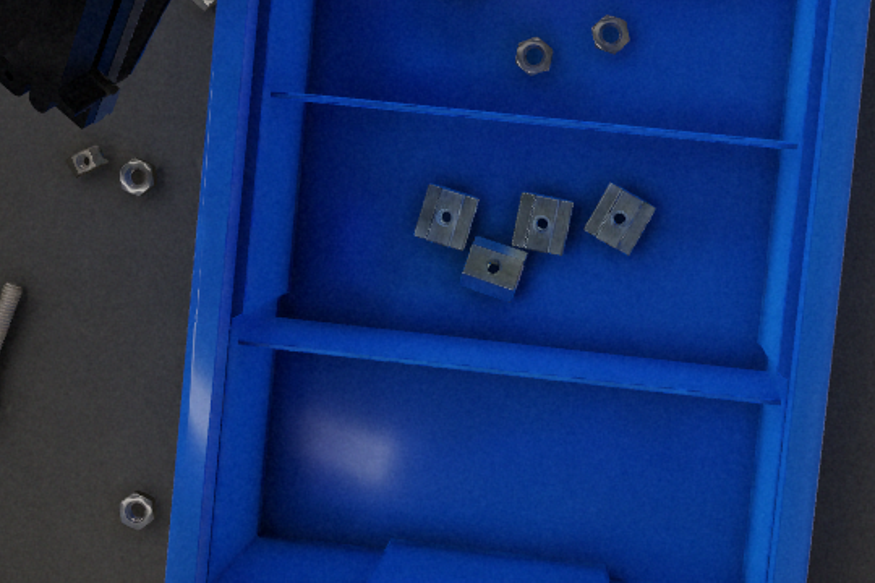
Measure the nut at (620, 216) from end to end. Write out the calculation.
True size: about 2.0 cm
Opposite edges: (606, 242), (633, 194)
Apparent size = sqrt((633 - 606)^2 + (242 - 194)^2) = 55 px
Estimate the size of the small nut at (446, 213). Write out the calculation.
True size: about 2.0 cm
Opposite edges: (437, 244), (454, 189)
Apparent size = sqrt((454 - 437)^2 + (244 - 189)^2) = 58 px
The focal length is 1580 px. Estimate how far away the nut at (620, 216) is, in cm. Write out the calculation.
Distance = focal length * true size / apparent size = 1580 * 2.0 / 55 = 57.5 cm
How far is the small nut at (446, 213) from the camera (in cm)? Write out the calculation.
Distance = focal length * true size / apparent size = 1580 * 2.0 / 58 = 54.5 cm
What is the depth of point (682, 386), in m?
0.52
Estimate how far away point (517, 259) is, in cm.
56.2
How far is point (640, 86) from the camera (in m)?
0.56
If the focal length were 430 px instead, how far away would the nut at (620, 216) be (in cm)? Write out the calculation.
Distance = focal length * true size / apparent size = 430 * 2.0 / 55 = 15.6 cm
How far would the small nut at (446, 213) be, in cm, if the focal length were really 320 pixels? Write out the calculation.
Distance = focal length * true size / apparent size = 320 * 2.0 / 58 = 11.0 cm
